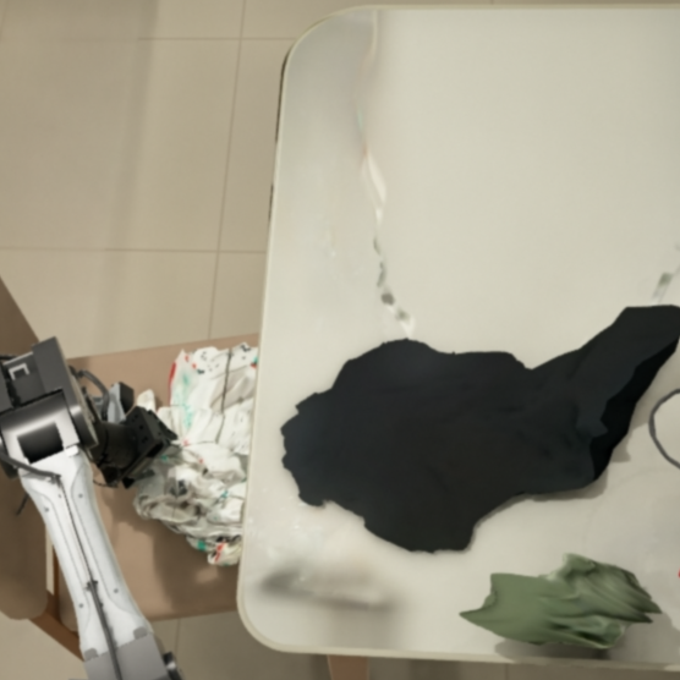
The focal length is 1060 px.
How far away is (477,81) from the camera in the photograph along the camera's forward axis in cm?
149.1

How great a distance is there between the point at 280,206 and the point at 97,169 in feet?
3.735

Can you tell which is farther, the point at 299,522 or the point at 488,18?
the point at 488,18

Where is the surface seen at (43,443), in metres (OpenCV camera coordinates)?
(-0.284, 0.099, 1.006)

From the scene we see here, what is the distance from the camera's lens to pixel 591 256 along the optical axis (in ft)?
4.451

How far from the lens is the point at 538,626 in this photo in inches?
41.03

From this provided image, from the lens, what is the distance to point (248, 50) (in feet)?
8.417

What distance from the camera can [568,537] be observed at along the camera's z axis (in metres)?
1.189

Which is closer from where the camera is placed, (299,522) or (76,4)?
(299,522)

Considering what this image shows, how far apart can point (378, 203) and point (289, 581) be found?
0.513 m

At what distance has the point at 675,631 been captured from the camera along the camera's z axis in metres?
1.139

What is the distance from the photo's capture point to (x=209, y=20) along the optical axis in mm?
2614

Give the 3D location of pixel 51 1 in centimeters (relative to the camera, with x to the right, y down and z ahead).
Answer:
(-71.6, -83.9, 265.9)

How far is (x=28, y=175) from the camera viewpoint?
7.928 ft

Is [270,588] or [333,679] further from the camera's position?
[333,679]

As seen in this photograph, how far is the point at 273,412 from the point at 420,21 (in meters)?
0.635

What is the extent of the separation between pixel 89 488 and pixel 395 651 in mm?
379
